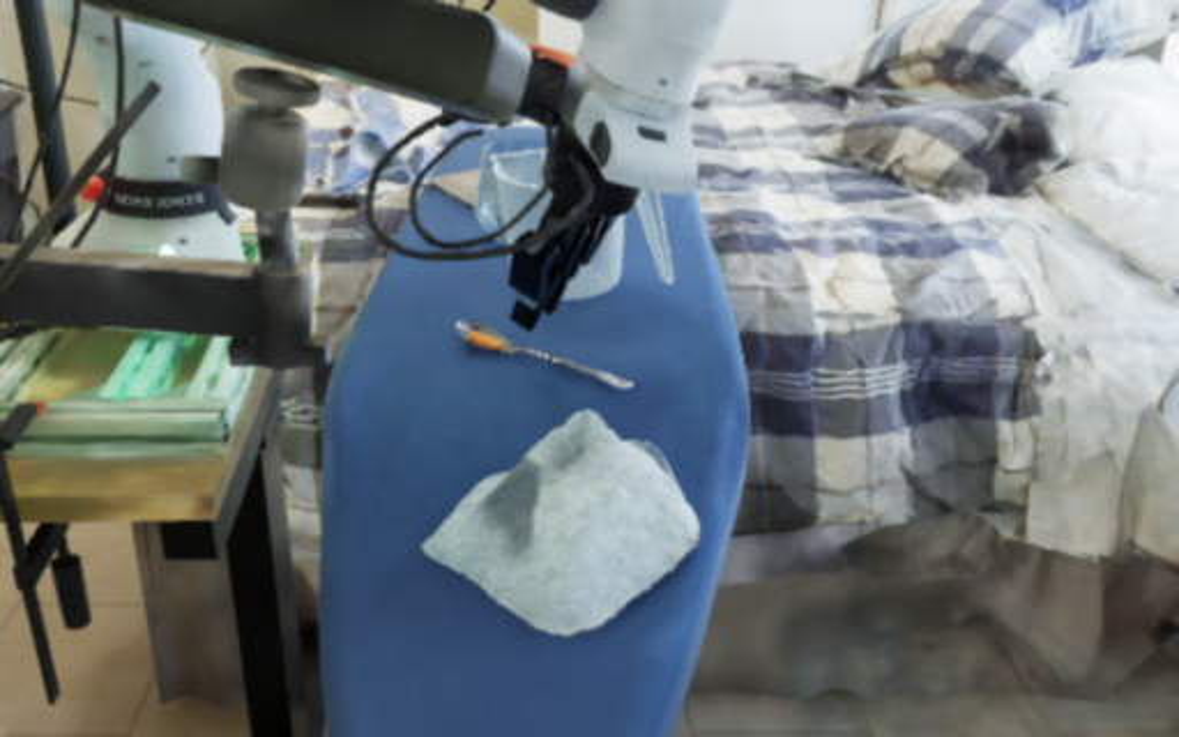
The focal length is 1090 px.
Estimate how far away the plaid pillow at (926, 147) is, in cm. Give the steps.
True span ≈ 50.6 cm
Edges: (805, 147), (1070, 147)
Apparent span = 1070 - 805 = 265 px
Distance from the camera = focal length · true span / apparent span = 1090 · 50.6 / 265 = 208.1 cm
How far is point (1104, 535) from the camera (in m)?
1.641
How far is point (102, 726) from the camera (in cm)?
173.0
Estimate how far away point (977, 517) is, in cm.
167.5
